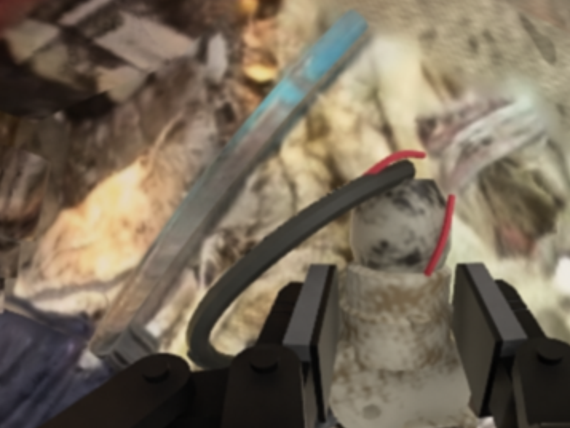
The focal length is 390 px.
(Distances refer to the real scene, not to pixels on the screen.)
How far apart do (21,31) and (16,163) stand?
9.9 centimetres

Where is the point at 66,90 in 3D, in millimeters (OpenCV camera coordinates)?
(-124, -63, 187)

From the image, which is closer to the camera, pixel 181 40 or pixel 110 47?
pixel 110 47

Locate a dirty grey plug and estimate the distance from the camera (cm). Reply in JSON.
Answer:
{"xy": [414, 232], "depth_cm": 8.8}

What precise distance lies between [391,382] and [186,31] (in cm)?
18.9

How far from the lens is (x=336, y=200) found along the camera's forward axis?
84 mm

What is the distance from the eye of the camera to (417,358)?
89 mm

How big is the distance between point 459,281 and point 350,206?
36mm

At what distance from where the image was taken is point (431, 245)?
0.09 m

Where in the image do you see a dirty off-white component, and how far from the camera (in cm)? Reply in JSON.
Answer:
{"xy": [406, 360], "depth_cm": 8.9}

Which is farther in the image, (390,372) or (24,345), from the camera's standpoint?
(24,345)

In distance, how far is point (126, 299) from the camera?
0.686 ft

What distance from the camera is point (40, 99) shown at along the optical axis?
184 millimetres

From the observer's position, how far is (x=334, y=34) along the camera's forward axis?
19.5 centimetres

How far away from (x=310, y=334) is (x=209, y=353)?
0.03 metres

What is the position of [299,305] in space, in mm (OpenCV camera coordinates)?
(3, 20, 82)

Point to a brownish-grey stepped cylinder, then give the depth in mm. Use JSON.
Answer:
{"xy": [8, 174], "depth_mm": 191}

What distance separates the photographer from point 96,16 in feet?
0.44

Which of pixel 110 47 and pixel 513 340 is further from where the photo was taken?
pixel 110 47

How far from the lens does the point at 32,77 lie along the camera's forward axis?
15.7 cm
